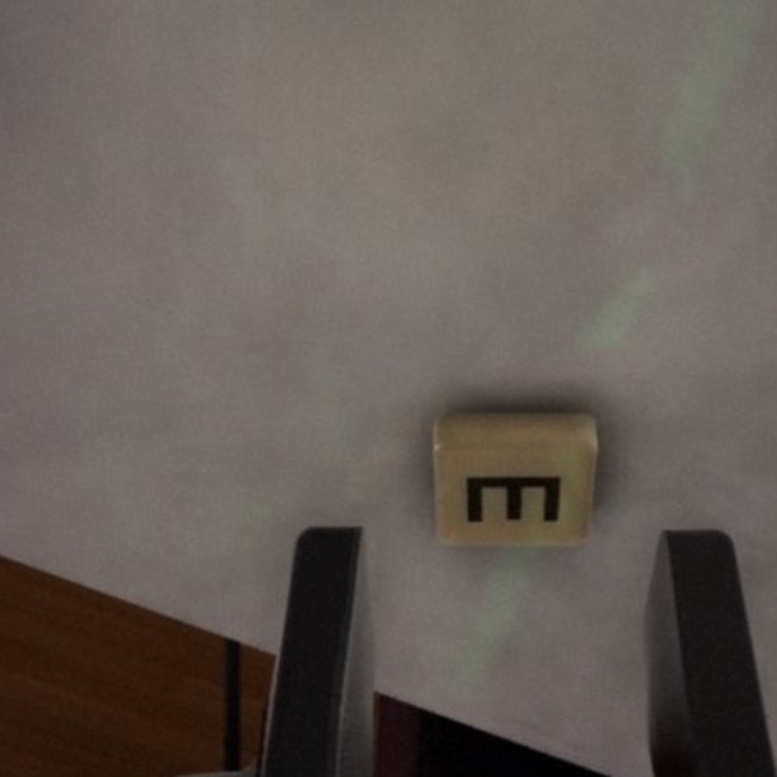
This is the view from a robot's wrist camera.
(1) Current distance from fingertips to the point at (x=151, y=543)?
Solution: Looks like 0.056 metres.
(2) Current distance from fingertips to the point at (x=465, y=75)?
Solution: Looks like 0.053 metres.
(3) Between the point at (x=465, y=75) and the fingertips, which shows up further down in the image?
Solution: In the image, the fingertips appear further down.
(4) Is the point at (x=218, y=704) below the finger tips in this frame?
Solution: Yes.
